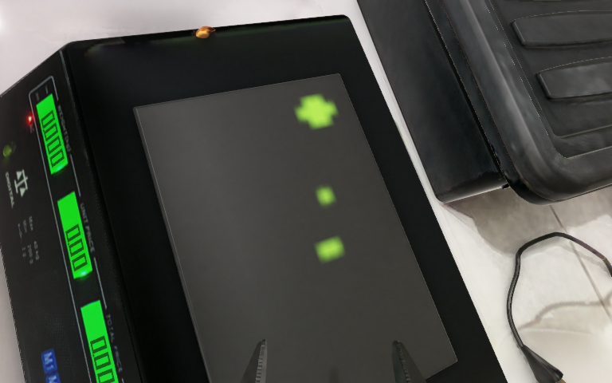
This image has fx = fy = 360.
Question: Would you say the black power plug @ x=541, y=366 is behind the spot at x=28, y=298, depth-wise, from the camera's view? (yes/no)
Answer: Yes

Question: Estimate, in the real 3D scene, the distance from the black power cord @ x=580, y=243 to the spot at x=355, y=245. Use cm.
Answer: Roughly 31 cm

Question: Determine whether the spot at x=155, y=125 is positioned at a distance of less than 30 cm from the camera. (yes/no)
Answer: Yes

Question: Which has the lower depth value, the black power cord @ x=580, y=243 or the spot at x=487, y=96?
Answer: The spot at x=487, y=96

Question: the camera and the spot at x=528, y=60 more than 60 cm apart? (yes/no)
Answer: No

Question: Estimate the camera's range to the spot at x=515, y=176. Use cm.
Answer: Roughly 27 cm

